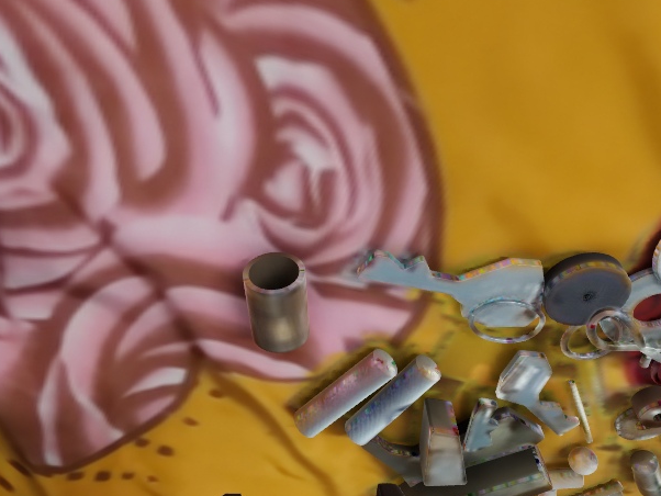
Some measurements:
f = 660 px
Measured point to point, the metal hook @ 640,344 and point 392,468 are 84 millimeters apart.
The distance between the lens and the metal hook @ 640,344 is 180 millimeters.
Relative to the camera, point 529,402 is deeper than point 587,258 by 30 millimeters.
